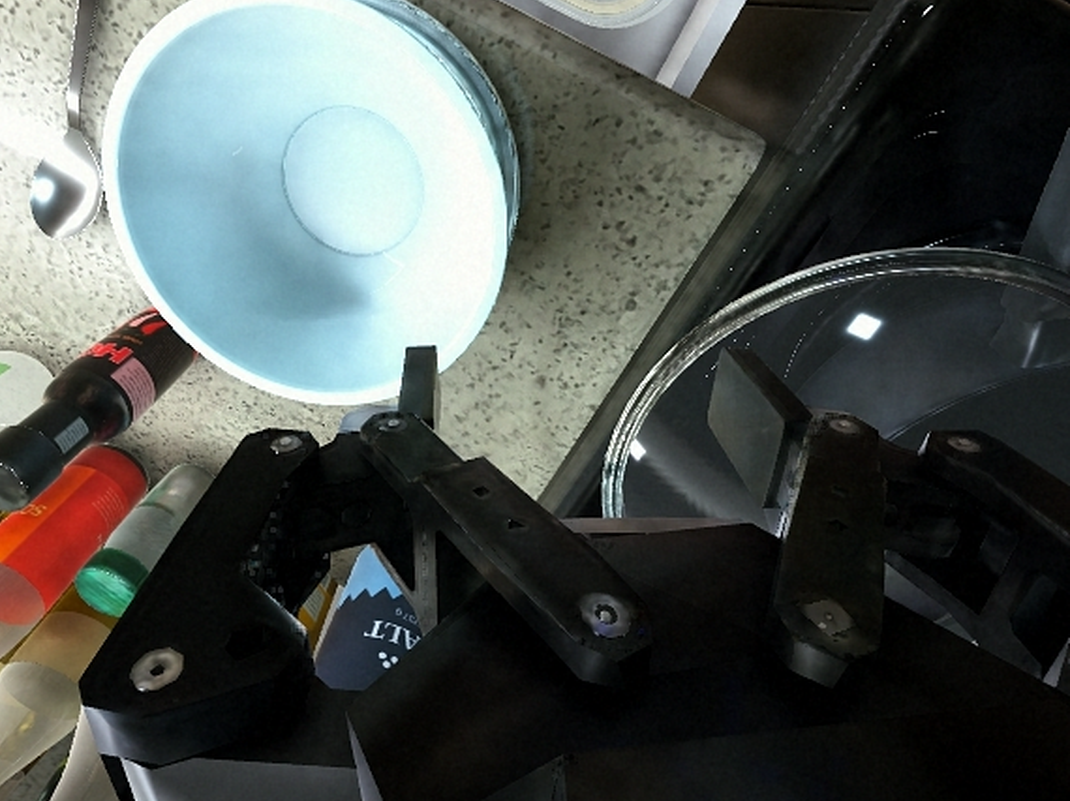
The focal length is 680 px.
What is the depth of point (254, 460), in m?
0.112
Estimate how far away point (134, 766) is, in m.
0.074
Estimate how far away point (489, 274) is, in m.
0.303
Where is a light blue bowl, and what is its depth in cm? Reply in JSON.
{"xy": [331, 119], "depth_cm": 35.5}
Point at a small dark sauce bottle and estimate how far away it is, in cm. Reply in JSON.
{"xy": [113, 376], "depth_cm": 36.9}
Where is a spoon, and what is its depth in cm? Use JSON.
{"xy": [64, 164], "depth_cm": 39.5}
